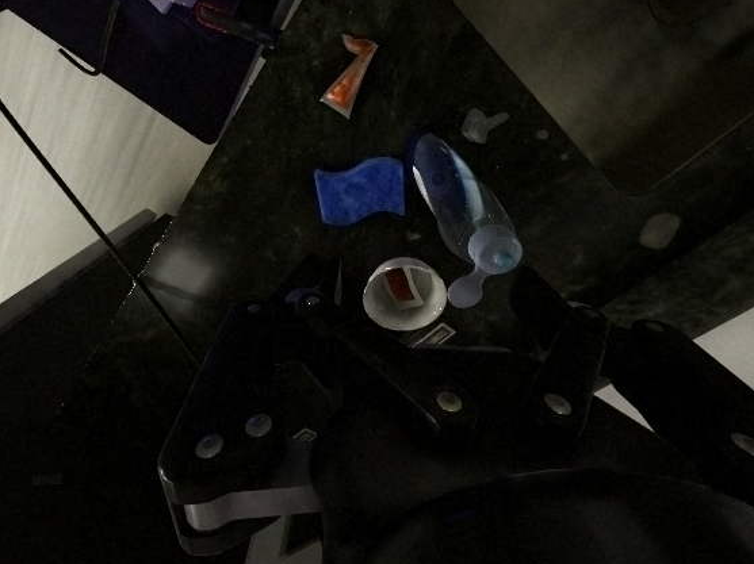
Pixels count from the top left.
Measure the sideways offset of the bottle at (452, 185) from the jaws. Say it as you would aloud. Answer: right three centimetres
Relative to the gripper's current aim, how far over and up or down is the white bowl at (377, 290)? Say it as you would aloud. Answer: left two centimetres / down eighteen centimetres
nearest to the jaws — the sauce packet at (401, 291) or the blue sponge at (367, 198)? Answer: the blue sponge
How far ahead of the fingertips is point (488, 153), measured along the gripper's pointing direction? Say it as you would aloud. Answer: twenty-six centimetres
